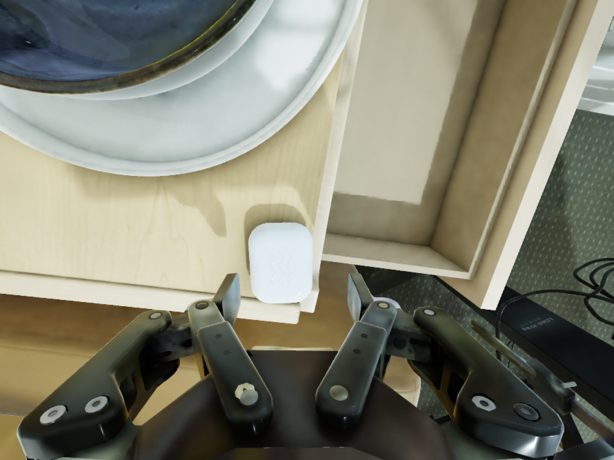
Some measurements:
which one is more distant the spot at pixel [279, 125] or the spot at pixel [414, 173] The spot at pixel [414, 173].
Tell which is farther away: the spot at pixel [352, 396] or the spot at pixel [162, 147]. The spot at pixel [162, 147].
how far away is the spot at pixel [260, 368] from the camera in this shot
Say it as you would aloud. Eighty-six millimetres.
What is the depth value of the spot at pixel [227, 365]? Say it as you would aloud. Eighty millimetres.
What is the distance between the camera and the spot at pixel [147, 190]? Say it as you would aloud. One hundred eighty-six millimetres.
